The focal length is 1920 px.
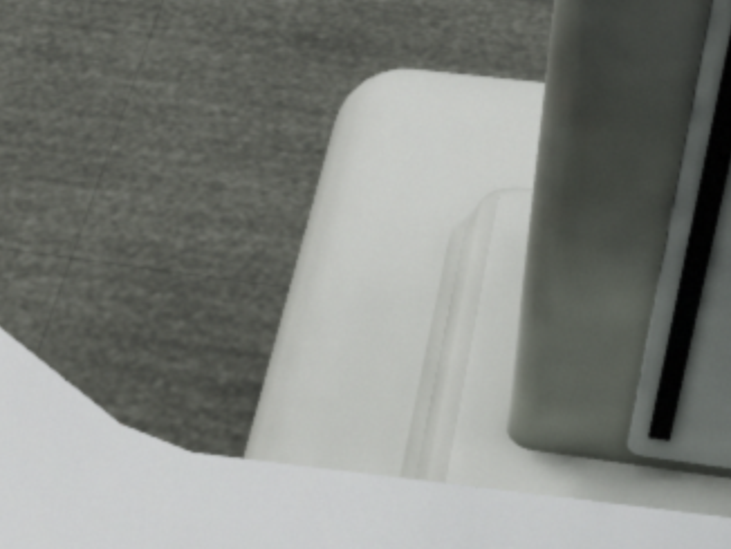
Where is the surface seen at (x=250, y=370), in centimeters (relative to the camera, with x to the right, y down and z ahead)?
(-8.5, 7.1, 142.2)

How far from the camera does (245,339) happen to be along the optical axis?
144.2 centimetres

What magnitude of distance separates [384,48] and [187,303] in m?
0.328

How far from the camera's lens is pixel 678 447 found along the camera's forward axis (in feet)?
3.032

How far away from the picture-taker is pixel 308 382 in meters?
1.033

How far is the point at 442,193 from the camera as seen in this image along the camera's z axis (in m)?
1.132

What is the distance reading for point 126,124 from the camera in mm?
1596

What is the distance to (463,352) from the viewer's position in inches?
39.28

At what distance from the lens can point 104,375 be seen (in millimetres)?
1416

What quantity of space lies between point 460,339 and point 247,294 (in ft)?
1.597

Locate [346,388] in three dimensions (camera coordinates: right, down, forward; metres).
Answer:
(-0.010, 0.061, 1.027)

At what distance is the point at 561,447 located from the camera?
94.2 cm

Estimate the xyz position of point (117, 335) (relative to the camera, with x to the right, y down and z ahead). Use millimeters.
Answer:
(-187, 45, 1443)

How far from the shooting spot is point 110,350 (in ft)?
4.699
